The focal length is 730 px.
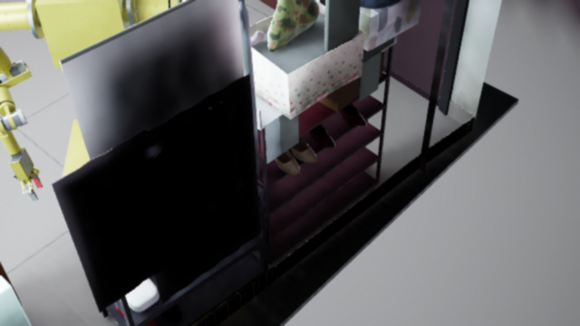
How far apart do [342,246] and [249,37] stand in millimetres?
1344

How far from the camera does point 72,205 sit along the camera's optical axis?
205.3cm

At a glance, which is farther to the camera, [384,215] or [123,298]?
[384,215]

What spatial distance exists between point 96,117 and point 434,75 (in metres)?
1.676

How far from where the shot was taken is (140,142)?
2112 mm

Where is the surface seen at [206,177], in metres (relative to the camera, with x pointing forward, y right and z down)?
(2.430, -0.278, 0.050)

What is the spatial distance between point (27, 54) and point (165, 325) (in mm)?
2119

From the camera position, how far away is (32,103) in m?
3.983

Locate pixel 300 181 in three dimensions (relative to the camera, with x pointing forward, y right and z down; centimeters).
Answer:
(309.1, 4.4, 7.8)

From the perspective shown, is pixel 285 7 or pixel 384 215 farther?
pixel 384 215

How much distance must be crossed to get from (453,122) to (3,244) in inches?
89.84

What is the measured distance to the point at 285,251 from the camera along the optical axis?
3.241 m

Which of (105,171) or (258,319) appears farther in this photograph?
(258,319)

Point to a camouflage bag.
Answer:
[306, 14]

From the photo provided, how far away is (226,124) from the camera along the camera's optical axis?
7.707ft

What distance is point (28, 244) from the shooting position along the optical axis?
3317 millimetres

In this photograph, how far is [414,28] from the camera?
149.46 inches

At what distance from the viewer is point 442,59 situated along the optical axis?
10.102 ft
